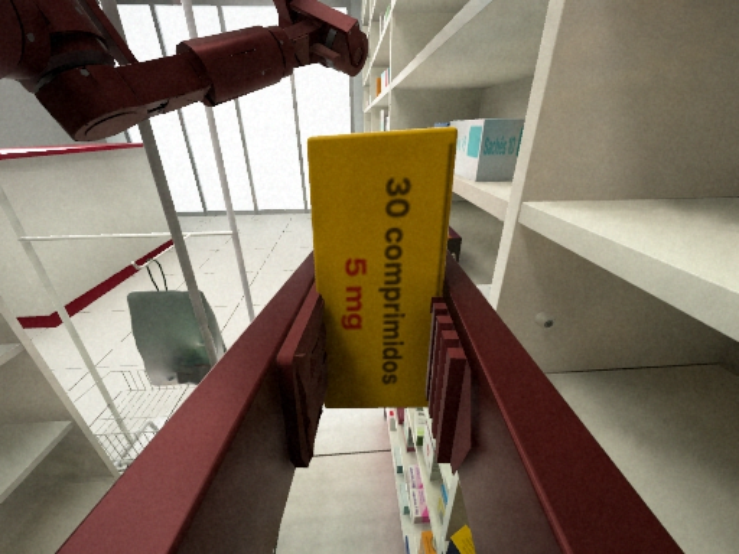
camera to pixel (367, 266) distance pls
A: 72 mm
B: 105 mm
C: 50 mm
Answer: C
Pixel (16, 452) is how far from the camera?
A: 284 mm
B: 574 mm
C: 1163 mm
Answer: B
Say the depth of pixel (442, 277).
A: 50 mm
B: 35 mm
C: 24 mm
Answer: A
